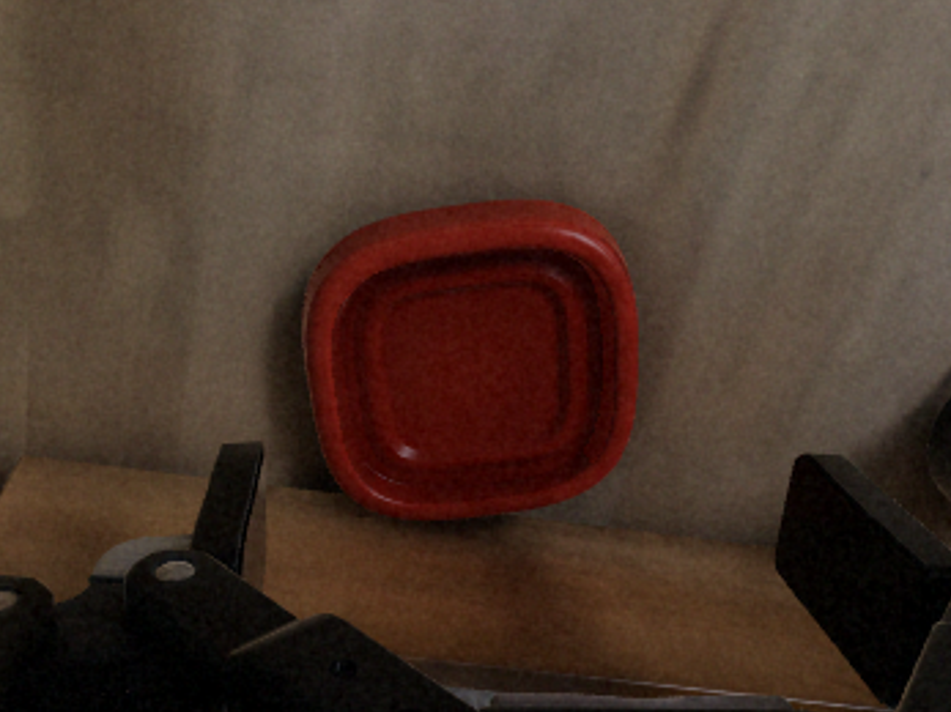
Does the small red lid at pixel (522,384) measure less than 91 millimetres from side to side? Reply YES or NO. YES
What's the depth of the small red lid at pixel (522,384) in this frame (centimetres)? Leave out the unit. 20.6
